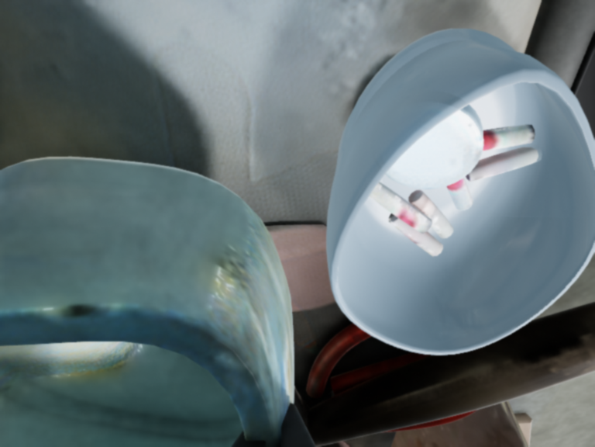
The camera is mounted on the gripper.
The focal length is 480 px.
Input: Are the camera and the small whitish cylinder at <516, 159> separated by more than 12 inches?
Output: No
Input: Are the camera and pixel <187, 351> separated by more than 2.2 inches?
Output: Yes
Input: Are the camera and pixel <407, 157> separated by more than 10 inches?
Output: No
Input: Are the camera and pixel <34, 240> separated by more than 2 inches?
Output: Yes
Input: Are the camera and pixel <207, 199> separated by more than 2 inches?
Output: Yes
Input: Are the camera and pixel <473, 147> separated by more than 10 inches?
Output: No
